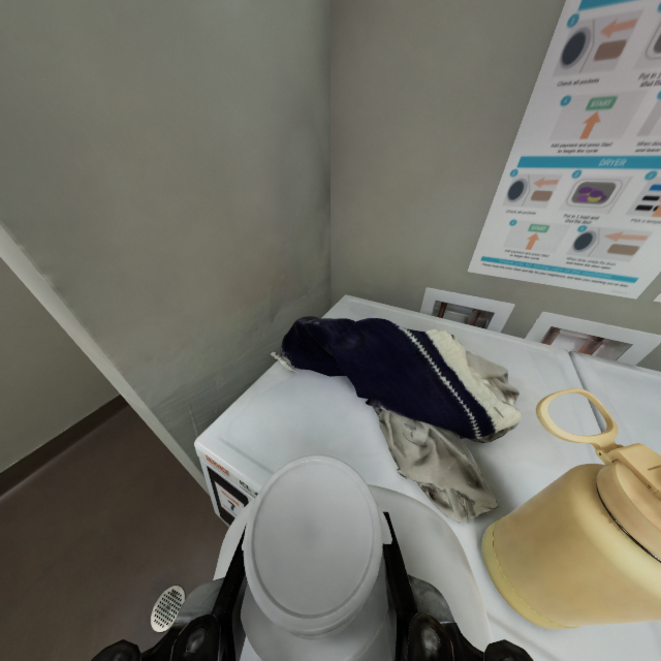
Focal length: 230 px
est. distance the dark blue knitted cloth at 398,382 to the yellow water bottle at 566,556	25.8 centimetres.
sensor-to-yellow water bottle at 566,556 distance	19.3 centimetres.
measured distance the grey beige cloth at 436,452 to the point at 440,608	34.5 centimetres.
